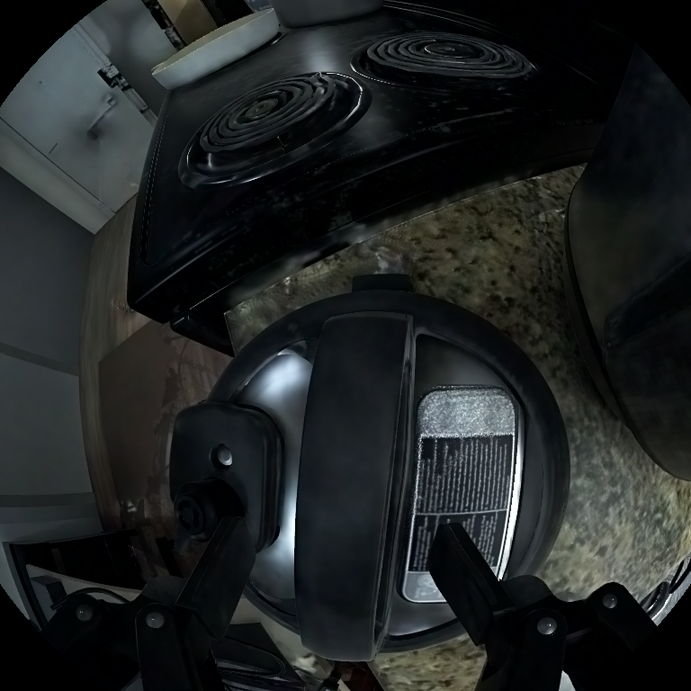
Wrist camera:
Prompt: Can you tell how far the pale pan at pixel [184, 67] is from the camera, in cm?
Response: About 27.2 centimeters from the camera.

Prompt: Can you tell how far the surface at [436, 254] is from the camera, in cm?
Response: About 19.4 centimeters from the camera.

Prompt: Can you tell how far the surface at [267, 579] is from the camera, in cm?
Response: About 11.6 centimeters from the camera.

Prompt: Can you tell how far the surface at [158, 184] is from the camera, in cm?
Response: About 22.1 centimeters from the camera.

